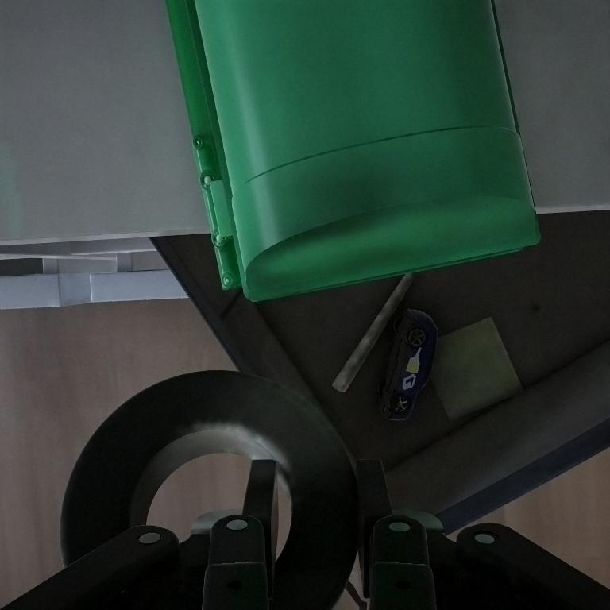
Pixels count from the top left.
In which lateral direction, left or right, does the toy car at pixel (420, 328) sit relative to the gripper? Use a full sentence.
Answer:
Aligning the TCP with the toy car at pixel (420, 328) requires a shift to the right.
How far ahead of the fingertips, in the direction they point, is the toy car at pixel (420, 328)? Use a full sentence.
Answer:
Along the tool axis, the toy car at pixel (420, 328) sits beyond the tool tip by 22.2 cm.
